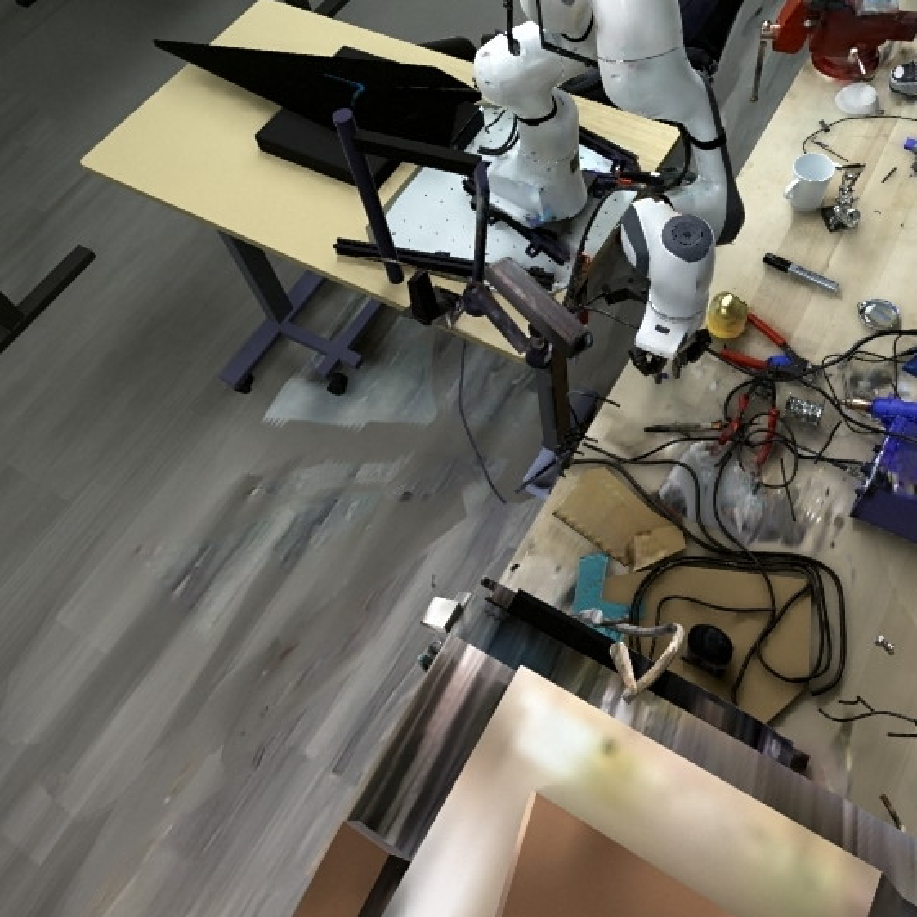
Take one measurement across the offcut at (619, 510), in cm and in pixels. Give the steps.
Physical size ≈ 10.4 cm
Edge pixels: (593, 543), (634, 493)
Apparent size = √((634 - 593)² + (543 - 493)²) = 65 px
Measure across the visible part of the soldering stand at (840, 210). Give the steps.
Physical size ≈ 10.9 cm
Edge pixels: (839, 231), (843, 173)
Apparent size = √((843 - 839)² + (231 - 173)²) = 58 px
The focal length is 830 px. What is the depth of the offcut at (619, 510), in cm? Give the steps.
Depth = focal length × physical size / apparent size = 830 × 10.4 / 65 = 132.8 cm
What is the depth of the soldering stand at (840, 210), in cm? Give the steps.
Depth = focal length × physical size / apparent size = 830 × 10.9 / 58 = 156.0 cm
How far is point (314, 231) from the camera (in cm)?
176.4
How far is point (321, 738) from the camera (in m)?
2.029
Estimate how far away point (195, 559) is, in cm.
230.5
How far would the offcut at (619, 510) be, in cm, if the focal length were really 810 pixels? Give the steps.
Depth = focal length × physical size / apparent size = 810 × 10.4 / 65 = 129.6 cm
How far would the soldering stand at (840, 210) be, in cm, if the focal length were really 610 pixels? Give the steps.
Depth = focal length × physical size / apparent size = 610 × 10.9 / 58 = 114.6 cm
